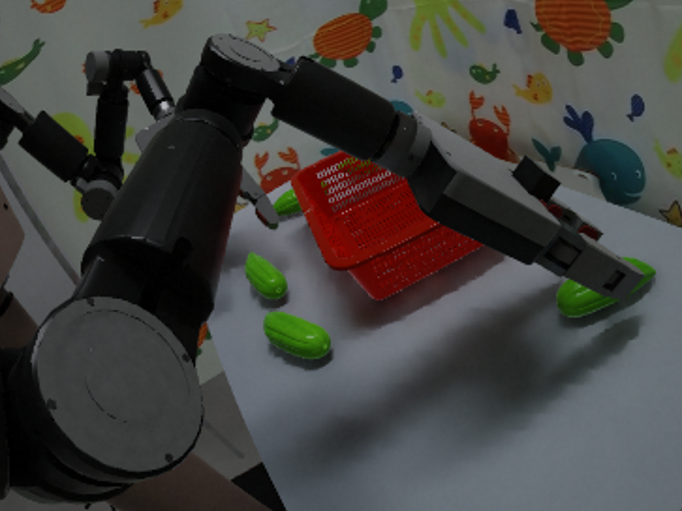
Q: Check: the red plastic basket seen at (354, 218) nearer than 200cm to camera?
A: Yes
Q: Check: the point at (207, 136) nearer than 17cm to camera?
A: No
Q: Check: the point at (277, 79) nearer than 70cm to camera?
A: Yes
